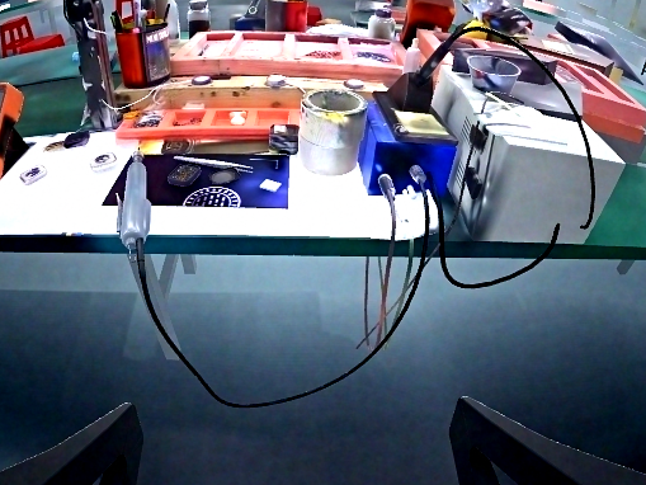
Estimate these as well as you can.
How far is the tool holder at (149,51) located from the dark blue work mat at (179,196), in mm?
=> approximately 307 millimetres
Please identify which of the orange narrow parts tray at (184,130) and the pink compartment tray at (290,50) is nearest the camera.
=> the orange narrow parts tray
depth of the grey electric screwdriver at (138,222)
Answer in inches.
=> approximately 18.1 inches
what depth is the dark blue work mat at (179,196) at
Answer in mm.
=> approximately 543 millimetres
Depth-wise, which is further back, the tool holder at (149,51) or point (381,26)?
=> point (381,26)
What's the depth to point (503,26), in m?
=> approximately 0.780 metres
